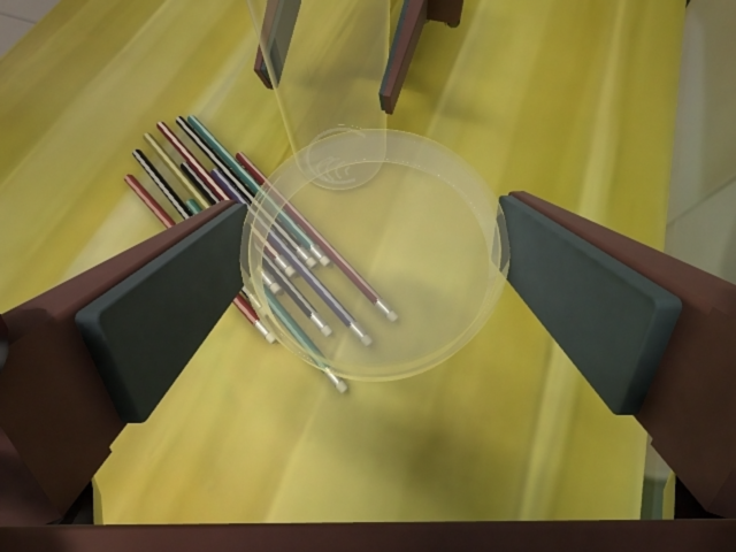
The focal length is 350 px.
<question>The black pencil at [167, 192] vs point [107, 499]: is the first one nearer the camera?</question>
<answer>No</answer>
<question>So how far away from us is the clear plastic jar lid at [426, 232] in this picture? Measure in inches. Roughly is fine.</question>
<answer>4 in, roughly.</answer>
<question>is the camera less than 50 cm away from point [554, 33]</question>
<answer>Yes</answer>
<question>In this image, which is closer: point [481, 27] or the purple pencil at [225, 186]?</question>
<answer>The purple pencil at [225, 186], by the look of it.</answer>
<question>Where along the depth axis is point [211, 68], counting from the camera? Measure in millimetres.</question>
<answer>Its depth is about 322 mm.</answer>
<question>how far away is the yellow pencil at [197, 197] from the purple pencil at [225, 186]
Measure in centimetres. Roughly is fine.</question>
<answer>approx 2 cm</answer>
